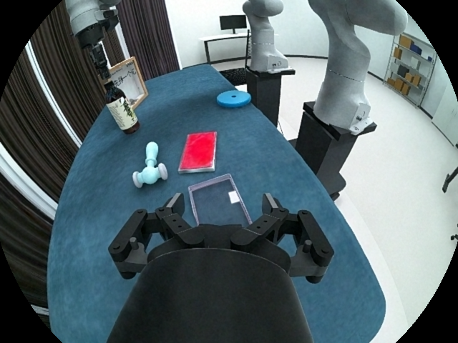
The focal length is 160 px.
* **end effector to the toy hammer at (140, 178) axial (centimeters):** 13
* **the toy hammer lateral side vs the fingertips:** left
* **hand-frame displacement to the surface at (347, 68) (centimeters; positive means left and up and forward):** [-27, 24, 14]
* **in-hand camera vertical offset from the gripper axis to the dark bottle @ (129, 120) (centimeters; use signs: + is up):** 12
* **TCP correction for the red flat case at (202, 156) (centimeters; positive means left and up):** [5, 2]
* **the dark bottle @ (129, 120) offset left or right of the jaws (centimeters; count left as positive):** 30
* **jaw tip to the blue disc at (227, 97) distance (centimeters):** 43
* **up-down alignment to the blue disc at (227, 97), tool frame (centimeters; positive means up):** 18
